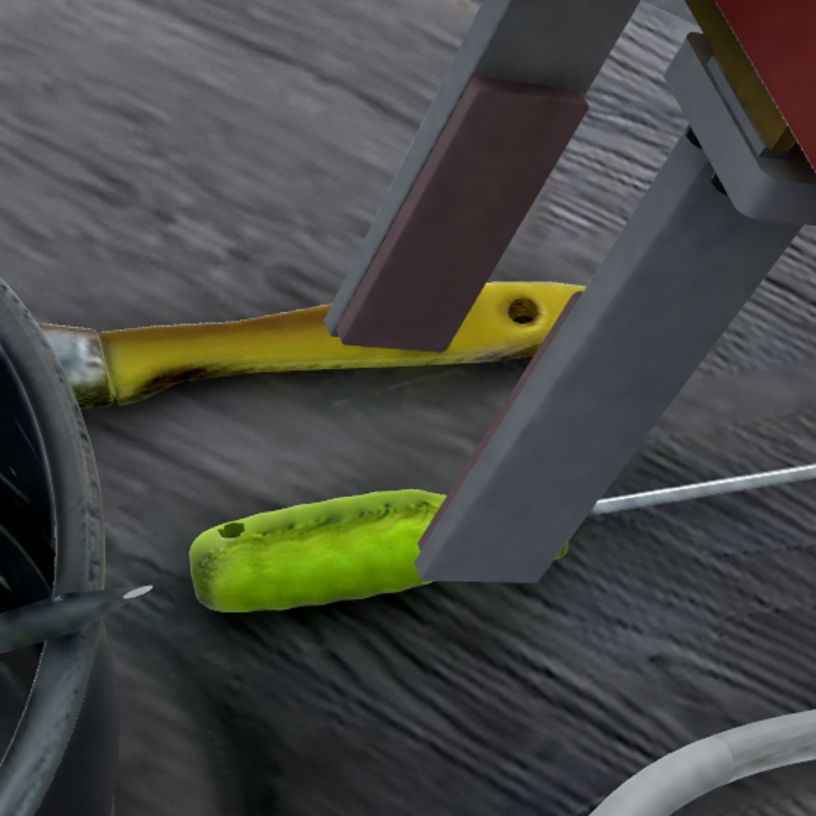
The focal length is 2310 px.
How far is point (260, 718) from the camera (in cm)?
46.8
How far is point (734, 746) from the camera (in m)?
0.422
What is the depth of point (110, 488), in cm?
49.5
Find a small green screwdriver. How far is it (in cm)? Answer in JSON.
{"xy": [353, 554], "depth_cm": 46.4}
